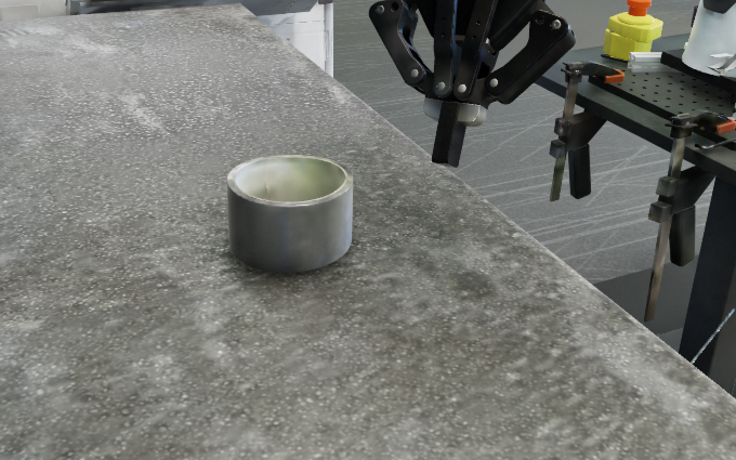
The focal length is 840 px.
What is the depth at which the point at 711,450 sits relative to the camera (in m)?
0.41

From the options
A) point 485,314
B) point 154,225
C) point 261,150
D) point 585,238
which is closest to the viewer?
point 485,314

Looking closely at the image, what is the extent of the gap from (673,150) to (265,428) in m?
0.79

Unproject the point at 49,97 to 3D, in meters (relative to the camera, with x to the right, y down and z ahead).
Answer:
(-0.305, -0.127, 0.823)

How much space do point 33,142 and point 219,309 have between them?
315 millimetres

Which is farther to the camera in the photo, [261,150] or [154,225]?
[261,150]

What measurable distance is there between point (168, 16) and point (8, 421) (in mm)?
768

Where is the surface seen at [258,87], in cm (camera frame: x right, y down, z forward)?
(-11.2, -14.6, 86.4)

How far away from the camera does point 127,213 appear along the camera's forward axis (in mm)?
618

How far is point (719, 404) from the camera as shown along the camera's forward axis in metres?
0.44

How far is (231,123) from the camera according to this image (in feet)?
2.54

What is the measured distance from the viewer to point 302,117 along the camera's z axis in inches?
31.18

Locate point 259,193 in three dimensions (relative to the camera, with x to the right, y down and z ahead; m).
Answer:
(-0.075, -0.026, 0.591)

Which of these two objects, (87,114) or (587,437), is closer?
(587,437)

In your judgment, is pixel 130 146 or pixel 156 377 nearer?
pixel 156 377

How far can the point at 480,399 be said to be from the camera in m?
0.44

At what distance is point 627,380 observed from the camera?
1.490 ft

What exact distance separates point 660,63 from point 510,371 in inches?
38.03

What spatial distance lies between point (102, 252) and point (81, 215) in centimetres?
5.9

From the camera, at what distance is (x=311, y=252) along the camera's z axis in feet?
1.78

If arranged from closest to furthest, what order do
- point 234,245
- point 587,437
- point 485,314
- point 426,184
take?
point 587,437 < point 485,314 < point 234,245 < point 426,184

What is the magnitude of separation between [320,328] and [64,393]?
14.1cm

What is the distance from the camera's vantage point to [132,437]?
0.41 meters
